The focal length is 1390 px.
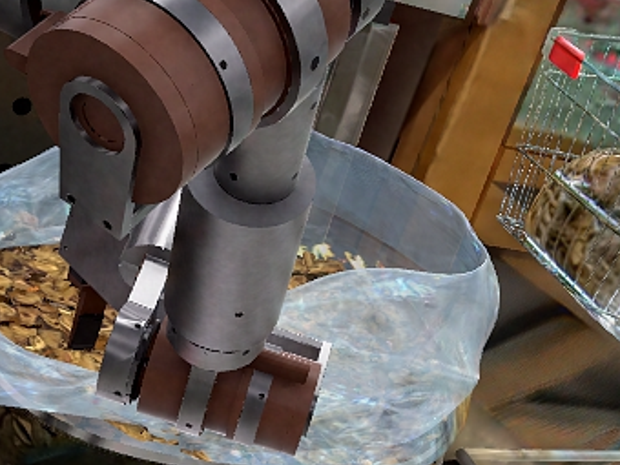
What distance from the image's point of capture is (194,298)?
804 mm

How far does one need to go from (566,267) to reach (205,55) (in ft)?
3.851

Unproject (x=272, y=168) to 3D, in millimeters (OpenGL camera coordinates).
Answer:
(-20, 34, -731)

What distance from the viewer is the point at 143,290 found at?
94.2 cm

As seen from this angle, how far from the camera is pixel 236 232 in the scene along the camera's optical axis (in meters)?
0.747

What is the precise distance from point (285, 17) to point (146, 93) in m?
0.073

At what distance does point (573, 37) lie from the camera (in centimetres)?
178.4

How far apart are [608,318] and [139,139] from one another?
3.818 ft

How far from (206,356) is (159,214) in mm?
167

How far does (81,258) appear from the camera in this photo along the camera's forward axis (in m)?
1.220

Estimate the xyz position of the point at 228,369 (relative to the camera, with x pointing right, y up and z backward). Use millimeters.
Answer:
(-51, -85, -861)

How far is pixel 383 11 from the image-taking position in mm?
1739

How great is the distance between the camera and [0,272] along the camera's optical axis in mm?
1428

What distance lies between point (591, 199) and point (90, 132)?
1155 mm

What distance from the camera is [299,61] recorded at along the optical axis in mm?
584

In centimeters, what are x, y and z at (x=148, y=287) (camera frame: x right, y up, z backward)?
(-11.0, -3.7, -94.5)

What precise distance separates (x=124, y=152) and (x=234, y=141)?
46 mm

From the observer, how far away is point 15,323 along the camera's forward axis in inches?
54.55
